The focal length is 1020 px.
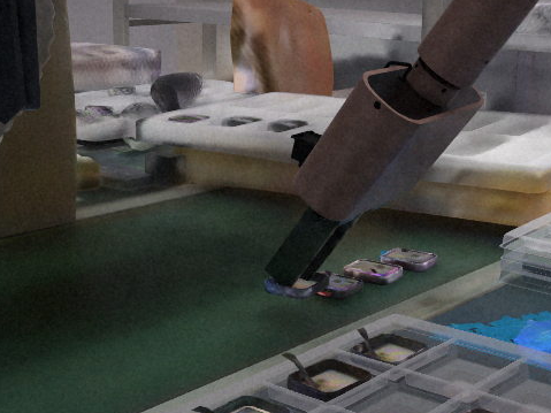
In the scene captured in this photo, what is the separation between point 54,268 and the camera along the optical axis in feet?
3.054

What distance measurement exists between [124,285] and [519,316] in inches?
13.22

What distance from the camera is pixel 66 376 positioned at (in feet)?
2.290

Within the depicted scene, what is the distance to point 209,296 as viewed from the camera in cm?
86.2

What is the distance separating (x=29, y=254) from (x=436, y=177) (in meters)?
0.415

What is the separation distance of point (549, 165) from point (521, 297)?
0.709 feet

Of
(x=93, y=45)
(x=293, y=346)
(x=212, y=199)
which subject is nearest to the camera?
(x=293, y=346)

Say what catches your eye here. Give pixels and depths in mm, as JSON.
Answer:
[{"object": "orange bag", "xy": [273, 61], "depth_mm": 1595}, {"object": "component tray", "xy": [548, 236], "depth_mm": 919}]

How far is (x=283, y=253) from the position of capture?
0.787 meters

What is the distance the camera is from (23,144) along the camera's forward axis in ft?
3.305

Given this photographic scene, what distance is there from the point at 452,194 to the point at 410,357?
1.400 ft

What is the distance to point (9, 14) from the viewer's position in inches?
10.60

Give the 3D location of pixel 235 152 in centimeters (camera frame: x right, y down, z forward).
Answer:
(-4.6, -6.2, 117.4)

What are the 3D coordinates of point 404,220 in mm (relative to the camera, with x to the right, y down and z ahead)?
(142, 15, 1114)

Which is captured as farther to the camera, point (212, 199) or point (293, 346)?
point (212, 199)

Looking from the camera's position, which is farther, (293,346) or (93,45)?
(93,45)

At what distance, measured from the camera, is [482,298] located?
855 mm

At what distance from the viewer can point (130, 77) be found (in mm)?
2111
